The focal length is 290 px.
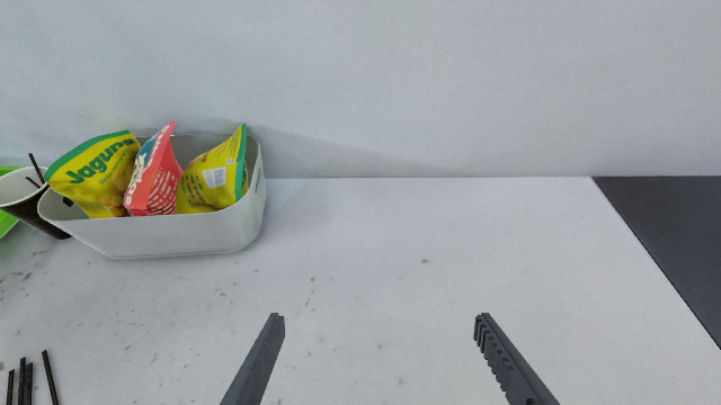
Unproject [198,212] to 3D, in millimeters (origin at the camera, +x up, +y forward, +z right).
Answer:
(-13, 401, -223)

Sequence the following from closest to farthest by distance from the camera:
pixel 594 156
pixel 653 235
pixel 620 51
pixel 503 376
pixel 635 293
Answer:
pixel 503 376 < pixel 620 51 < pixel 635 293 < pixel 653 235 < pixel 594 156

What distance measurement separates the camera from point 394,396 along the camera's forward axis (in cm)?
31.2

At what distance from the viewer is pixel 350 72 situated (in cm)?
38.1

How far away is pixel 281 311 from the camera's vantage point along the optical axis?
371mm

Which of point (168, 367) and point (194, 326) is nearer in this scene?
point (168, 367)

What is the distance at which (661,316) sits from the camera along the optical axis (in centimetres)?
36.9

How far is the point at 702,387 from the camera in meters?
0.32

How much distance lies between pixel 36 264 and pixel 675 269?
90.2 centimetres

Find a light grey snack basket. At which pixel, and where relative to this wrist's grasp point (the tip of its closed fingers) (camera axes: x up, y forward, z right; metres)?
(225, 235), offset (0.015, 0.246, -0.189)

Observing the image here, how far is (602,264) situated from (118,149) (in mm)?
694

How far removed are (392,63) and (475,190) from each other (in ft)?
0.86

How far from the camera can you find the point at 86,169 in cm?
36.2

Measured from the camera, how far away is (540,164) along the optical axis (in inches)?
20.11

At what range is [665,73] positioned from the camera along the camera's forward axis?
388 millimetres

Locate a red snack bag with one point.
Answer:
(148, 180)

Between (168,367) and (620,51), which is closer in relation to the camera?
(168,367)

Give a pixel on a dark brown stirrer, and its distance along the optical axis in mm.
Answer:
(54, 392), 311 mm

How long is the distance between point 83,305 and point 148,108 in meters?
0.28

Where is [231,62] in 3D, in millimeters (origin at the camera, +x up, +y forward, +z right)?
(178, 369, -164)
